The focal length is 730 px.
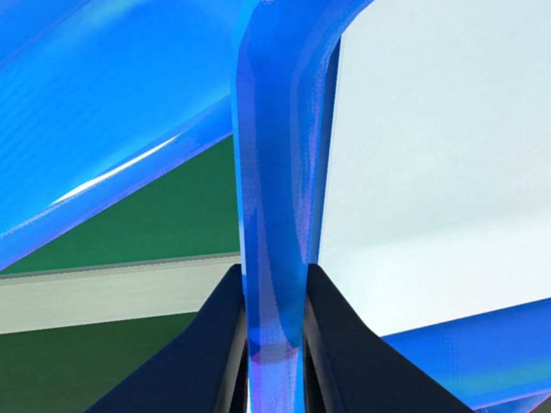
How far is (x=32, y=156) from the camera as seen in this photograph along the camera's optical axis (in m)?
0.150

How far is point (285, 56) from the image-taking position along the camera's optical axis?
7.4cm

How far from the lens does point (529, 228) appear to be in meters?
0.171

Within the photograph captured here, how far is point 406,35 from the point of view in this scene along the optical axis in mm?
107

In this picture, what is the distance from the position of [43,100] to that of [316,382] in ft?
0.260

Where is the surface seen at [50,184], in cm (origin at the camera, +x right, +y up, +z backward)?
(-4.5, 0.4, -14.6)

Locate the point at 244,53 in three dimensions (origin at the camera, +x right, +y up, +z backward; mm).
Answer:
(-3, 16, -74)

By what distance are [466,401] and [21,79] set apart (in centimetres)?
14.5

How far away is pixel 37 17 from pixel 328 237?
75mm

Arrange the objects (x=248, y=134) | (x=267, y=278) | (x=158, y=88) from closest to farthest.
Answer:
(x=248, y=134), (x=267, y=278), (x=158, y=88)

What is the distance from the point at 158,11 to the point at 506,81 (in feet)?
0.214

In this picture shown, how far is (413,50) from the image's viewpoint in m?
0.110

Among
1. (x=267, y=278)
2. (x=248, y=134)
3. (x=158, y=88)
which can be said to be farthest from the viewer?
(x=158, y=88)

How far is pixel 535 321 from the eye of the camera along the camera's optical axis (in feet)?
0.709

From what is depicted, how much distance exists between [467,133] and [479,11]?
0.030 m

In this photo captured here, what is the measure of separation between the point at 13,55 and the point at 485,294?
13.2cm

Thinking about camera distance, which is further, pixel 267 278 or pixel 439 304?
pixel 439 304

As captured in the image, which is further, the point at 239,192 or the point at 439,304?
the point at 439,304

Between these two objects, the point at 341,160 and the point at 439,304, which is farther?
the point at 439,304

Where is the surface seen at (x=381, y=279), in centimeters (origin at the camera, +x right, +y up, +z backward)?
(2.5, -1.7, -17.4)

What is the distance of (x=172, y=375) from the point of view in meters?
0.094

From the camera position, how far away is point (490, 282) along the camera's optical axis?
19.2 centimetres

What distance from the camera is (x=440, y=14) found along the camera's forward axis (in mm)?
105
